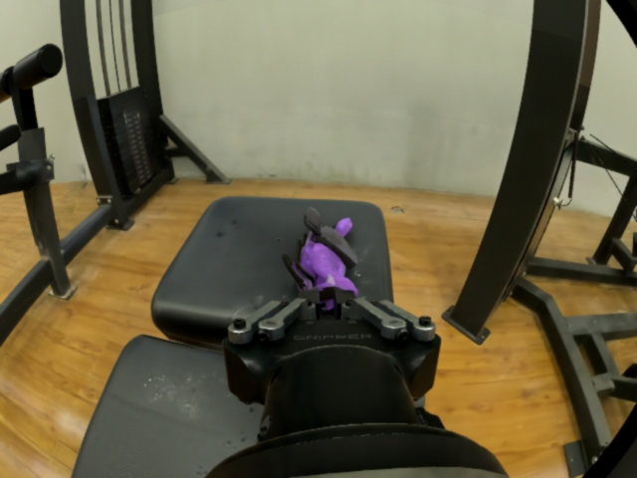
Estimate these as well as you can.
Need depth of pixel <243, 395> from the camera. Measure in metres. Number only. 0.110
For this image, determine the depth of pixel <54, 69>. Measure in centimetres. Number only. 49.1
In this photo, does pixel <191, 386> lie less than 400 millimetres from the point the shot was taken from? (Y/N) Y.
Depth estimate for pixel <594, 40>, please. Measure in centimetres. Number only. 47.8
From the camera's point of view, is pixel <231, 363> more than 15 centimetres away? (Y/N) N.
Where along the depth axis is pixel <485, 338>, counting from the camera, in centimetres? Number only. 72.5
